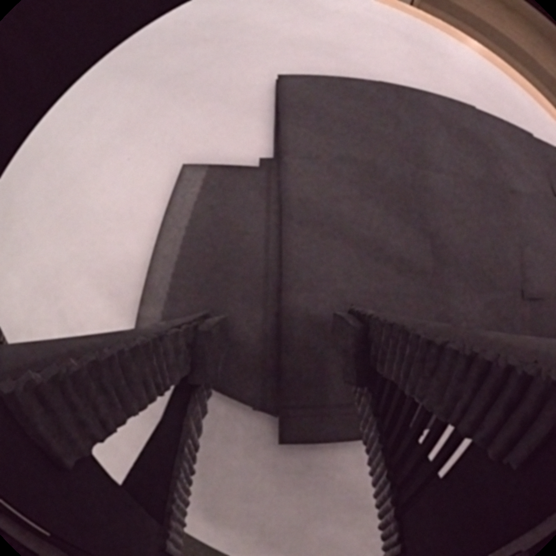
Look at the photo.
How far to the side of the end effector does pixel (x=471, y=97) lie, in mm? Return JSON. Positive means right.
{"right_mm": 162}
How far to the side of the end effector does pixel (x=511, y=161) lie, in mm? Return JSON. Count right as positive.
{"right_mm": 162}
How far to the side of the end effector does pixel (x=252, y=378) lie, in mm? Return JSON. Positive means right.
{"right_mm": -12}
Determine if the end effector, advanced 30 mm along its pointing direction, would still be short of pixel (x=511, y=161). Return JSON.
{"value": true}
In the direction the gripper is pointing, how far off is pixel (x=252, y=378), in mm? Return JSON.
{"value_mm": 13}
